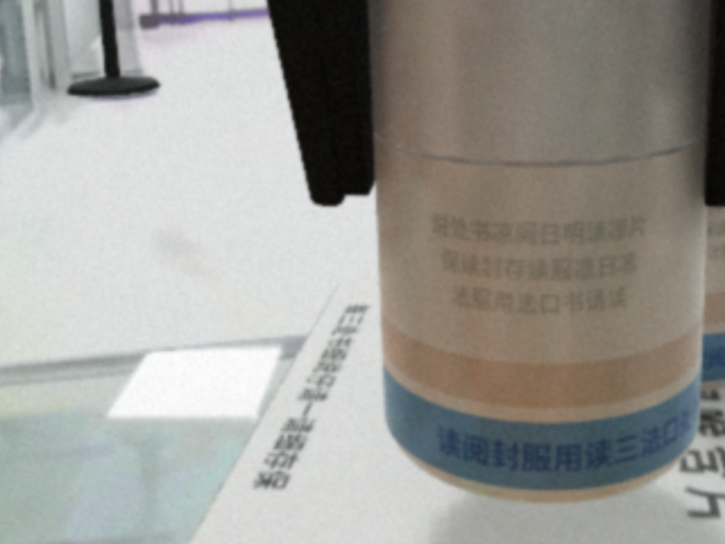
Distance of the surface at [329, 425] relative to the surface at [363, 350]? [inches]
around 1.1 in

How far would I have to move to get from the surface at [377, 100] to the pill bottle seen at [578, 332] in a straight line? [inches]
around 1.4 in

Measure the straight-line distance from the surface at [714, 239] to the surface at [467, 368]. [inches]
around 2.5 in

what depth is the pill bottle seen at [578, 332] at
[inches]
around 4.4 in

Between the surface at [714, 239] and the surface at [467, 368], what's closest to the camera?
the surface at [467, 368]

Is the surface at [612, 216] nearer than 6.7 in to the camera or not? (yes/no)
yes

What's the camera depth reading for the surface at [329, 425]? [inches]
around 6.7 in

